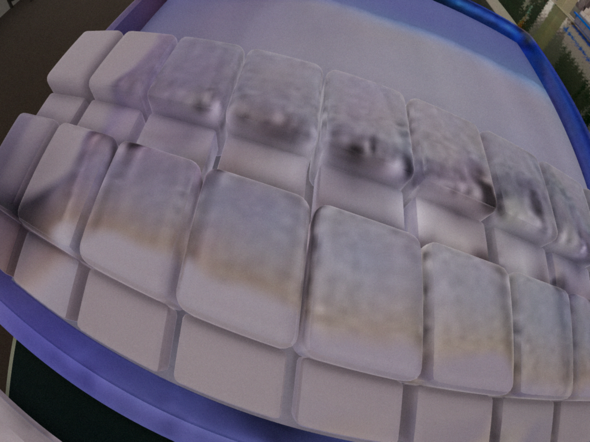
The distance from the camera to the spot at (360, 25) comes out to 19.9 cm.
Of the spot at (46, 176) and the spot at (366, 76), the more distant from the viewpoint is the spot at (366, 76).
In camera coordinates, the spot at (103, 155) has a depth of 9.5 cm.
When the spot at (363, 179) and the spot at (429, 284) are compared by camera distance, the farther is the spot at (363, 179).
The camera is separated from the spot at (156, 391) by 8.9 cm.
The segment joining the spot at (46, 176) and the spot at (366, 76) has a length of 17.7 cm.
